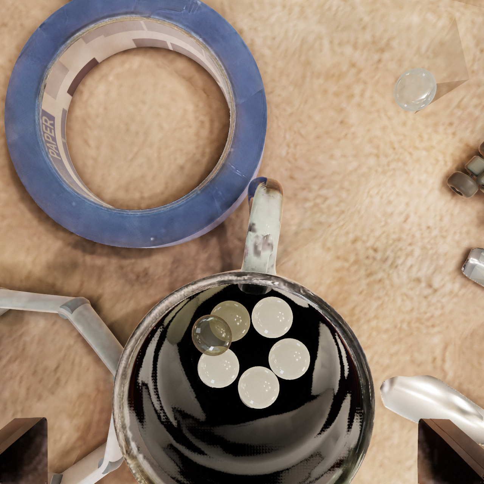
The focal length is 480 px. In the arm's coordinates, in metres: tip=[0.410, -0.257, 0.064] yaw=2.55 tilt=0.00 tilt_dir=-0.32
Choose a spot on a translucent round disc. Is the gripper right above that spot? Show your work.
Translucent round disc: at (217, 335)
Spot straight below the gripper: (236, 358)
Error right in the image ~ -0.008 m
Error up in the image ~ 0.012 m
Image right, in the arm's axes = (cos(yaw), sin(yaw)) = (cos(2.55), sin(2.55)) = (-0.830, 0.558)
Image up, in the arm's axes = (-sin(yaw), cos(yaw)) = (-0.558, -0.830)
Move = error right * image right + error up * image up = -0.008 * (-0.830, 0.558) + 0.012 * (-0.558, -0.830) = (0.000, -0.014) m
New position = tip + move = (0.410, -0.257) + (0.000, -0.014) = (0.410, -0.271) m
Distance to move = sqrt(0.000**2 + (-0.014)**2) = 0.014 m
Lined up (within 0.02 m)? 0.014 < 0.02, so yes
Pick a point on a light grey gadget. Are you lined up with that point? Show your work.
Light grey gadget: at (96, 329)
Spot straight below the gripper: (236, 358)
Error right in the image ~ -0.057 m
Error up in the image ~ 0.015 m
Image right, in the arm's axes = (cos(yaw), sin(yaw)) = (cos(2.55), sin(2.55)) = (-0.830, 0.558)
Image up, in the arm's axes = (-sin(yaw), cos(yaw)) = (-0.558, -0.830)
Move = error right * image right + error up * image up = -0.057 * (-0.830, 0.558) + 0.015 * (-0.558, -0.830) = (0.039, -0.044) m
New position = tip + move = (0.410, -0.257) + (0.039, -0.044) = (0.449, -0.301) m
Distance to move = sqrt(0.039**2 + (-0.044)**2) = 0.059 m
Lined up (within 0.02 m)? 0.059 >= 0.02, so no
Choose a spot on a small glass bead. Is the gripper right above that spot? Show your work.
Small glass bead: at (418, 81)
Spot straight below the gripper: (236, 358)
Error right in the image ~ 0.080 m
Error up in the image ~ 0.121 m
Image right, in the arm's axes = (cos(yaw), sin(yaw)) = (cos(2.55), sin(2.55)) = (-0.830, 0.558)
Image up, in the arm's axes = (-sin(yaw), cos(yaw)) = (-0.558, -0.830)
Move = error right * image right + error up * image up = 0.080 * (-0.830, 0.558) + 0.121 * (-0.558, -0.830) = (-0.134, -0.056) m
New position = tip + move = (0.410, -0.257) + (-0.134, -0.056) = (0.276, -0.313) m
Distance to move = sqrt((-0.134)**2 + (-0.056)**2) = 0.145 m
Lined up (within 0.02 m)? 0.145 >= 0.02, so no
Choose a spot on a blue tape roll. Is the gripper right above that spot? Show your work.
Blue tape roll: at (56, 179)
Spot straight below the gripper: (236, 358)
Error right in the image ~ -0.073 m
Error up in the image ~ 0.076 m
Image right, in the arm's axes = (cos(yaw), sin(yaw)) = (cos(2.55), sin(2.55)) = (-0.830, 0.558)
Image up, in the arm's axes = (-sin(yaw), cos(yaw)) = (-0.558, -0.830)
Move = error right * image right + error up * image up = -0.073 * (-0.830, 0.558) + 0.076 * (-0.558, -0.830) = (0.018, -0.104) m
New position = tip + move = (0.410, -0.257) + (0.018, -0.104) = (0.428, -0.361) m
Distance to move = sqrt(0.018**2 + (-0.104)**2) = 0.106 m
Lined up (within 0.02 m)? 0.106 >= 0.02, so no
